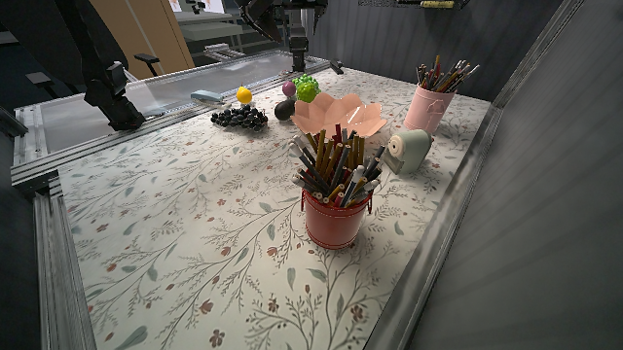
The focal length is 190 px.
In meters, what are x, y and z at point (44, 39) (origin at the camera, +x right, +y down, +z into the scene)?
(-1.702, -0.865, 1.197)

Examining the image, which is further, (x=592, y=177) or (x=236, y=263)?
(x=236, y=263)

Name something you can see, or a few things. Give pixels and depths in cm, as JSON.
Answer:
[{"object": "pink pencil cup", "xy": [431, 106], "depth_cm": 49.1}, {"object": "red pencil cup", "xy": [329, 219], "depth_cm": 24.3}, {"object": "pale green pencil sharpener", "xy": [400, 148], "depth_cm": 38.1}, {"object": "black grapes", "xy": [237, 119], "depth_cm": 50.8}]

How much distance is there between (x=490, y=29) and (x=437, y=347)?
939 mm

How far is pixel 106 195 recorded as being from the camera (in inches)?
15.03

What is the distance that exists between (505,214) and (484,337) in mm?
149

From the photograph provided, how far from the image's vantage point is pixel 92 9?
131.1 centimetres

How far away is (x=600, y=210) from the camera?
4.28 inches

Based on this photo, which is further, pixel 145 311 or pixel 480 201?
pixel 480 201

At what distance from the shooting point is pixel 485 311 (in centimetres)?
15.1

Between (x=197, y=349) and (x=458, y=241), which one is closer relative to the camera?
(x=197, y=349)

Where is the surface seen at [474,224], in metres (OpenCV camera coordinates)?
(0.256, 0.077, 0.295)

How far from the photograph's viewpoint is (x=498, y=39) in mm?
638

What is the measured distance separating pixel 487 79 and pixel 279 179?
87.2 centimetres

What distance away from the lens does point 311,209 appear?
25.6 centimetres

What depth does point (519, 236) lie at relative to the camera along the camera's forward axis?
168 millimetres

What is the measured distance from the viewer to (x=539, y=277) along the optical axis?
4.76 inches

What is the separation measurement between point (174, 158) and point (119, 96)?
10.73 inches
